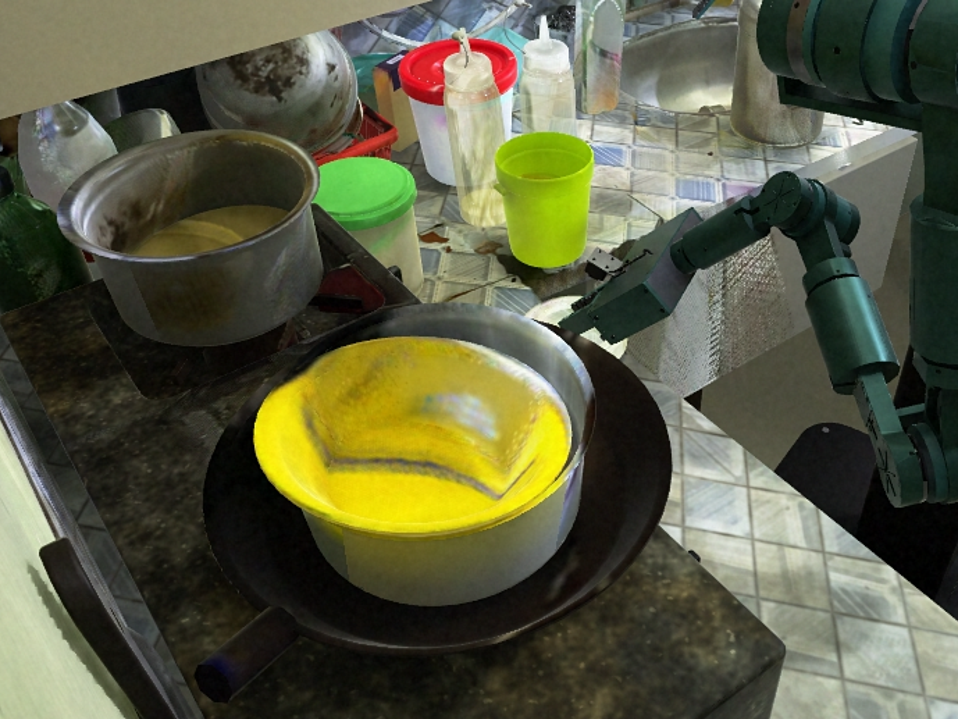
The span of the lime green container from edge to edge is 109 millimeters.
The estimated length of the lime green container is 173 millimeters.
